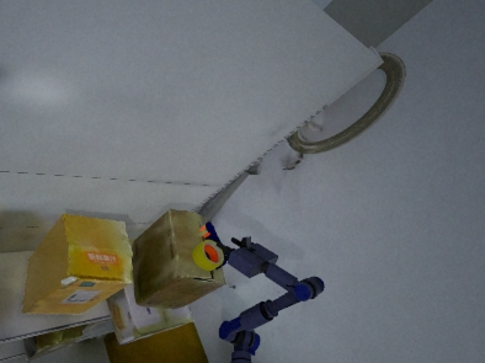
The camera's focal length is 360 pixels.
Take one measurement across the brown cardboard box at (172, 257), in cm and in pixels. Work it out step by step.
Actual size ≈ 35.9 cm
Endpoints: (162, 214), (184, 306)
Apparent size = √((184 - 162)² + (306 - 214)²) = 95 px
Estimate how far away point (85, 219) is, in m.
1.093
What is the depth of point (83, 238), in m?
1.039
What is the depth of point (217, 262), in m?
1.184
